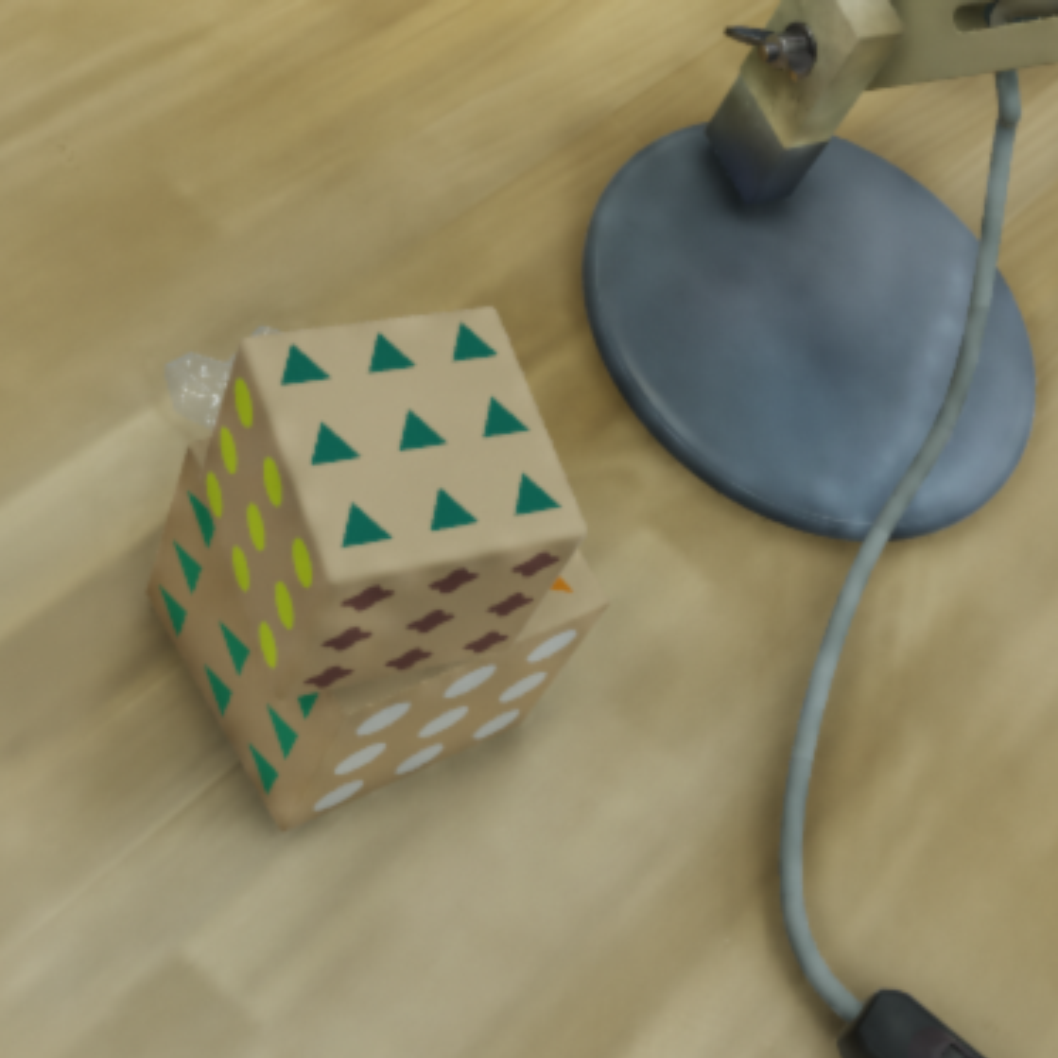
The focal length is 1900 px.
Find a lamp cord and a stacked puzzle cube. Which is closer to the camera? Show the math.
Lamp cord: at (823, 662), depth ≈ 50.7 cm
Stacked puzzle cube: at (387, 455), depth ≈ 35.8 cm
Depths: 35.8 < 50.7
Closer to the camera: stacked puzzle cube
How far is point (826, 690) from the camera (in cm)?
50.5
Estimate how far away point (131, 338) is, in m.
0.489
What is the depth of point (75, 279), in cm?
49.0
